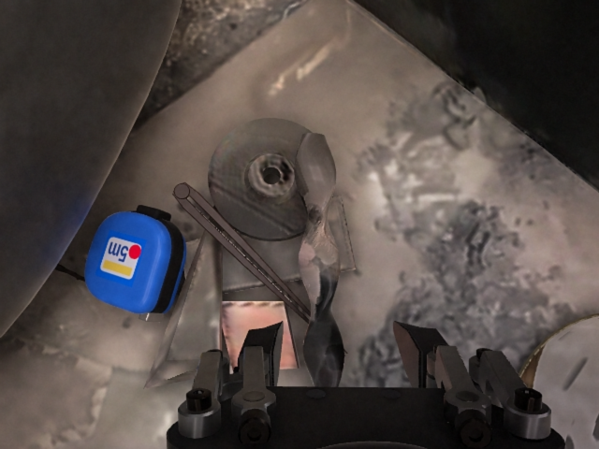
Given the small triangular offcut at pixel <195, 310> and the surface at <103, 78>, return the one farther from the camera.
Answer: The small triangular offcut at pixel <195, 310>
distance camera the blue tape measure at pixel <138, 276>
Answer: 0.306m
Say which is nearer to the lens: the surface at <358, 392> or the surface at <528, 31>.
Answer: The surface at <358, 392>
